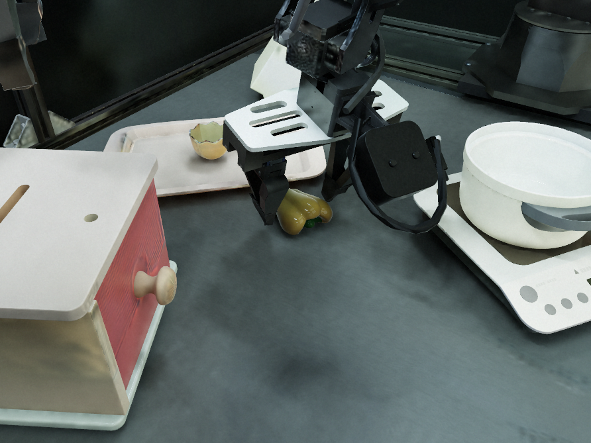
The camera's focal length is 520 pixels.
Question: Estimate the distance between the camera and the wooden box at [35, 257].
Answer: 286 millimeters.

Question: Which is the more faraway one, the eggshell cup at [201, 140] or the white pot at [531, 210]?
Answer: The eggshell cup.

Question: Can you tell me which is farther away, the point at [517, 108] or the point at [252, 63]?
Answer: The point at [252, 63].

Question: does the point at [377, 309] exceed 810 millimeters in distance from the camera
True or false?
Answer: False.

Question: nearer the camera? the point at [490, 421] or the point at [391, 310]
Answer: The point at [490, 421].

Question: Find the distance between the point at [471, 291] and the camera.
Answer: 420 millimeters.

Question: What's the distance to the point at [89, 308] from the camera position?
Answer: 268 millimeters.

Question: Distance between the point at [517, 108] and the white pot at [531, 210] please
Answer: 363 millimeters.

